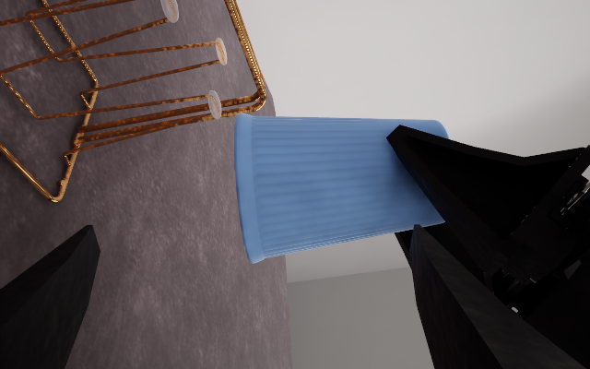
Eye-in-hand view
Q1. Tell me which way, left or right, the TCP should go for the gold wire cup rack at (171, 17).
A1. left

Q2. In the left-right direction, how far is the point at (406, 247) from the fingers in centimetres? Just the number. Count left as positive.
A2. -7.4

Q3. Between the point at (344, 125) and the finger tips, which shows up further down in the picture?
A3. the finger tips

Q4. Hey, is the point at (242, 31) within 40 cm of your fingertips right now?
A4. yes

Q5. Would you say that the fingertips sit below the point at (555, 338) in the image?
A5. no

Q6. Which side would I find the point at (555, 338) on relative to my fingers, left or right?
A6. right

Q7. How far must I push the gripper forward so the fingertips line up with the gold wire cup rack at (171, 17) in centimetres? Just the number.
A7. 19.8

